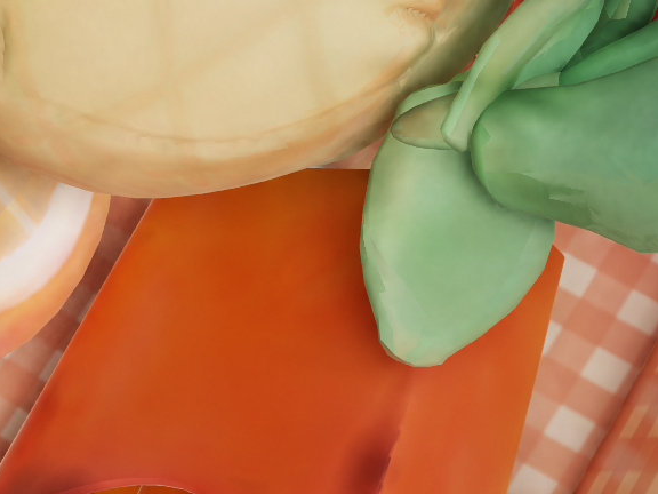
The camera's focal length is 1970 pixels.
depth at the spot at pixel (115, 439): 10 inches
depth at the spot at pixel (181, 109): 9 inches
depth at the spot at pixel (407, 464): 10 inches
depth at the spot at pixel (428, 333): 9 inches
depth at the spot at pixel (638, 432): 12 inches
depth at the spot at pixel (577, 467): 12 inches
